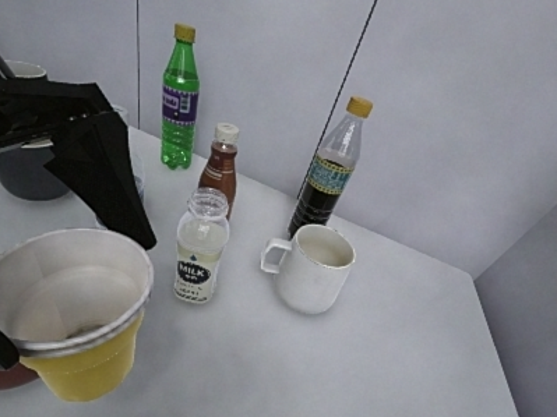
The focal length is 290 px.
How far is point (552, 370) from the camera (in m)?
0.373
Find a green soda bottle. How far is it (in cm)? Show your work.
Pixel: (186, 80)
Opposite edges: (162, 95), (198, 96)
Span in pixels = √((198 − 162)² + (96 − 95)²) = 36 px
Physical span ≈ 5.9 cm
Depth = focal length × physical span ÷ span in pixels = 290 × 5.9 ÷ 36 = 47.5 cm
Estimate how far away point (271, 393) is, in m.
0.301
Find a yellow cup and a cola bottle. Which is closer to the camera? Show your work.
Yellow cup: pixel (60, 321), depth ≈ 18.2 cm
Cola bottle: pixel (337, 163), depth ≈ 39.2 cm
Depths: 18.2 < 39.2
Closer to the camera: yellow cup
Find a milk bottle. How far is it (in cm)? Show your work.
Pixel: (196, 276)
Opposite edges: (177, 242), (225, 246)
Span in pixels = √((225 − 177)² + (246 − 242)²) = 48 px
Physical span ≈ 4.9 cm
Depth = focal length × physical span ÷ span in pixels = 290 × 4.9 ÷ 48 = 29.6 cm
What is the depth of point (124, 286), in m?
0.179
